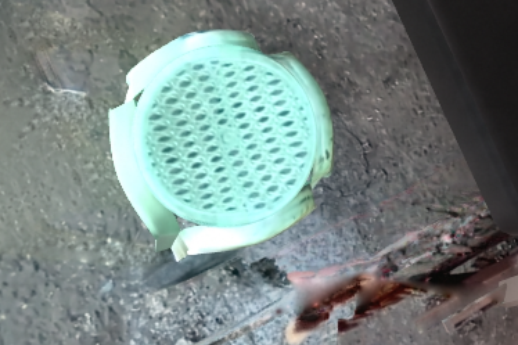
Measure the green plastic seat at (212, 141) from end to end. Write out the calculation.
Physical size ≈ 32.7 cm
Opposite edges: (115, 166), (330, 112)
Size in pixels = √((330 − 115)² + (166 − 112)²) = 222 px
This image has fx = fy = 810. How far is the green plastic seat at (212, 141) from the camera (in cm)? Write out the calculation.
Distance = focal length × physical size / size in pixels = 810 × 32.7 / 222 = 119.3 cm
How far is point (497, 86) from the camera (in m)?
1.465
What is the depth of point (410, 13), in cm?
154.3
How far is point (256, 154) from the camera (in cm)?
120.9
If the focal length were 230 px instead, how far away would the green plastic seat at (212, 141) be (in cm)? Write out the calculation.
Distance = focal length × physical size / size in pixels = 230 × 32.7 / 222 = 33.9 cm
